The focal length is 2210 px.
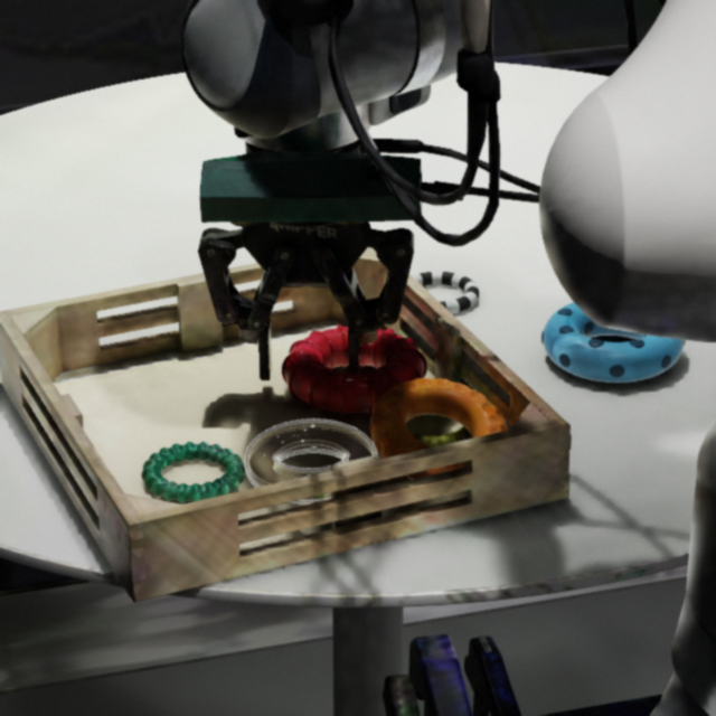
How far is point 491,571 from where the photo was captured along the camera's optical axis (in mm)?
1309

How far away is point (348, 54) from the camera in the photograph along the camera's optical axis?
123.9cm

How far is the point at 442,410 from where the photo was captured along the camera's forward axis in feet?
4.68

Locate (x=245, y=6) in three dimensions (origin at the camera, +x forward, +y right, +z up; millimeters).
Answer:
(1211, -62, 193)

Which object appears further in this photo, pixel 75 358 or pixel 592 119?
pixel 75 358

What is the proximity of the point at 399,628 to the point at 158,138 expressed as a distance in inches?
18.70

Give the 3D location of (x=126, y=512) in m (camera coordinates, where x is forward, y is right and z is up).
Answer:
(1.269, -0.133, -0.089)

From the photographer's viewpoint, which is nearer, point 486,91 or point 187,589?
point 486,91

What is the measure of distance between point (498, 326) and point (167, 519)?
0.41 meters

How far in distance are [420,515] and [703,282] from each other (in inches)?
20.68

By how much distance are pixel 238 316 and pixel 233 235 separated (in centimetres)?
5.7

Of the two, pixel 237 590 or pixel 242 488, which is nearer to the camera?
pixel 237 590

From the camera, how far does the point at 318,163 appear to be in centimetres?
134.8

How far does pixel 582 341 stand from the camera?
151.0cm

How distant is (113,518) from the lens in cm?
128.8

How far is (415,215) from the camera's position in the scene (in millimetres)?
1131

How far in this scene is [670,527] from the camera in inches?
53.10

